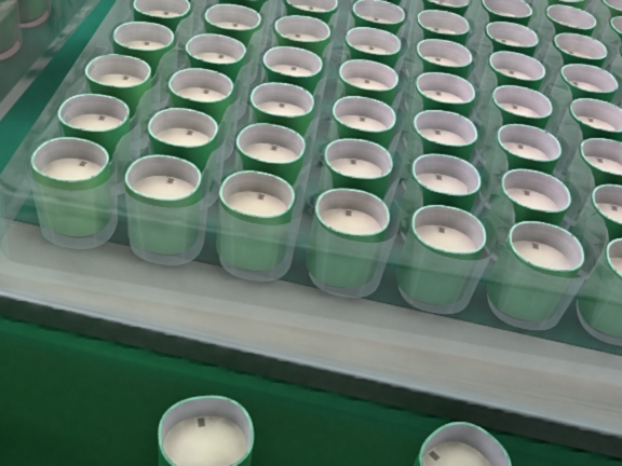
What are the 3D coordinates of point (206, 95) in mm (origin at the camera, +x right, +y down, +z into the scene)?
(-52, -69, 371)

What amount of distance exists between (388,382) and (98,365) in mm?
115

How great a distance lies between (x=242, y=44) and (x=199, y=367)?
177mm

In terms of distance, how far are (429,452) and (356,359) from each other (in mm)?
52

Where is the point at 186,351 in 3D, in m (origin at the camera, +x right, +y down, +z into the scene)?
(-0.050, 0.048, 0.300)

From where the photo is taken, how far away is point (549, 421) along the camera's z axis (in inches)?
11.43

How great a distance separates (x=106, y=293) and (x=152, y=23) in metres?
0.163

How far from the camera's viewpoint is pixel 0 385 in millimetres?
282

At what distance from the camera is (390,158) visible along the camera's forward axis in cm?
33.6

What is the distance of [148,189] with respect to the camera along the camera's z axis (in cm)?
31.5

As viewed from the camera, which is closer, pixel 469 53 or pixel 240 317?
pixel 240 317

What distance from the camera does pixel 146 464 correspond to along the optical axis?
26.8 cm

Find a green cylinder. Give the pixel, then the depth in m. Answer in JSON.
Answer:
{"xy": [543, 247], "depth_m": 0.322}

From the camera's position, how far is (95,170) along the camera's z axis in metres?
0.319

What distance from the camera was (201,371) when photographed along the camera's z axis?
11.80 inches

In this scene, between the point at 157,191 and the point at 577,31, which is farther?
the point at 577,31

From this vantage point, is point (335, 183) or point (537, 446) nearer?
point (537, 446)

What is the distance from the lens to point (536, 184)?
34.7 cm
